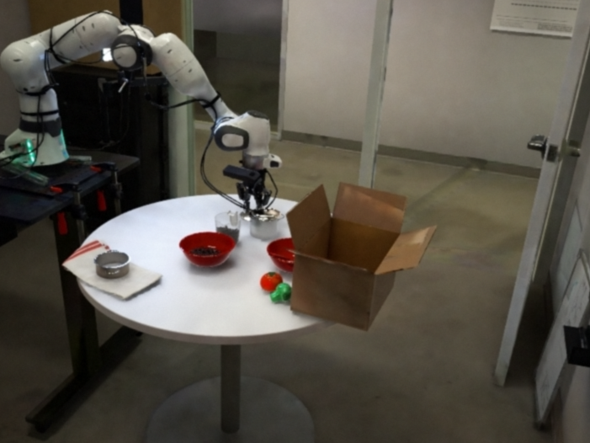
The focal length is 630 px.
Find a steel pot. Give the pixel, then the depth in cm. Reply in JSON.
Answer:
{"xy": [257, 225], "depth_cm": 200.1}

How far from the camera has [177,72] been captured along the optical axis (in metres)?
1.908

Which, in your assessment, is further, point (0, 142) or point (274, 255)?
point (0, 142)

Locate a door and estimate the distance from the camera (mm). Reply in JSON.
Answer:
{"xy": [571, 77], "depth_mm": 2025}

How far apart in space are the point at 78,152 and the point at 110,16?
2.087ft

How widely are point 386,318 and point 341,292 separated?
1473 millimetres

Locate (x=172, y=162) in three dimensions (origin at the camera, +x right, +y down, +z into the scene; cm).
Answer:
(-73.2, -35.3, 376.9)

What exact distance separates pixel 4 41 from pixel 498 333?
2.843 m

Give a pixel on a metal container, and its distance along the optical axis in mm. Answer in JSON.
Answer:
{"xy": [120, 258], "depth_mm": 1796}

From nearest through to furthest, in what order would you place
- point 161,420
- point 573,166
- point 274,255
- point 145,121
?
point 274,255, point 161,420, point 573,166, point 145,121

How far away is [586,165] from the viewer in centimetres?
274.6

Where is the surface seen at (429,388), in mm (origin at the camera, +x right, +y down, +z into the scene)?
(540, 670, 2518)

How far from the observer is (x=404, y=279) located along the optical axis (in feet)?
10.875

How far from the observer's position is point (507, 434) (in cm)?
230.1

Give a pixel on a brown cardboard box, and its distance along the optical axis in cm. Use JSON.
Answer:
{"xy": [346, 285], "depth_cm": 154.0}

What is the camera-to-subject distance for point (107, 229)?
2029 mm

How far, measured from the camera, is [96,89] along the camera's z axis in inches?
126.16

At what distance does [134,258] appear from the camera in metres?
1.859

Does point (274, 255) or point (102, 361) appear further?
point (102, 361)

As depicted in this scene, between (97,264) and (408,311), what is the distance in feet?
5.695

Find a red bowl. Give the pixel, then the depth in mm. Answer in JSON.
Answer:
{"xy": [214, 260], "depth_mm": 1796}

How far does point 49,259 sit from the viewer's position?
3316mm

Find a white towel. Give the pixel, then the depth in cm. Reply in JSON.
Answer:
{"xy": [141, 280], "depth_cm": 172.1}
